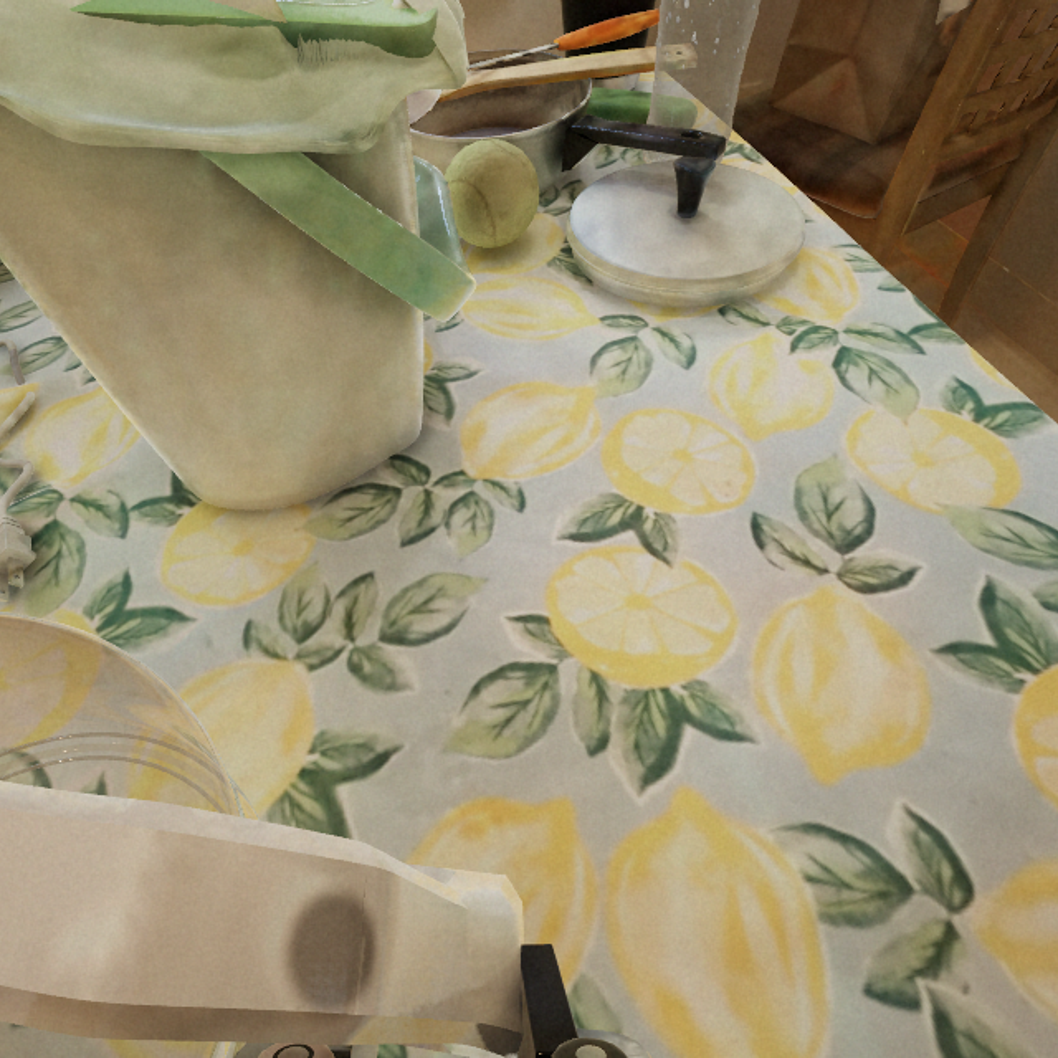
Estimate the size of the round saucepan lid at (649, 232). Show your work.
Physical size ≈ 15.0 cm
Opposite edges: (565, 232), (804, 232)
Apparent size = 804 - 565 = 239 px
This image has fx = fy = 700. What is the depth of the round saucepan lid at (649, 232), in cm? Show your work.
Distance = focal length × physical size / apparent size = 700 × 15.0 / 239 = 43.9 cm
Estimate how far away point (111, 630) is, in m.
0.329
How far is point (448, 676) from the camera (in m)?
0.300
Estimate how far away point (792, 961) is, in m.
0.227
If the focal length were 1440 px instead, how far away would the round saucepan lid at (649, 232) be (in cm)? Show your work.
Distance = focal length × physical size / apparent size = 1440 × 15.0 / 239 = 90.4 cm
